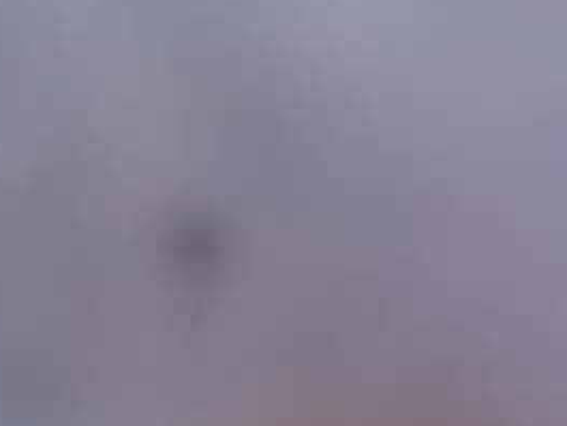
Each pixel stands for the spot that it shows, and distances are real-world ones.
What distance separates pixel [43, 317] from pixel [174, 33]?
about 0.44 meters
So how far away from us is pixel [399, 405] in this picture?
about 4.11 meters
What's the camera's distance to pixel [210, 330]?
about 4.06 meters
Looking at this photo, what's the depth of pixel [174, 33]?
about 3.92 meters
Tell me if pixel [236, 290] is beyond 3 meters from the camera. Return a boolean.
true
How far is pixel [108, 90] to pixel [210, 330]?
about 0.37 meters
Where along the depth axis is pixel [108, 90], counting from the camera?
about 3.94 meters
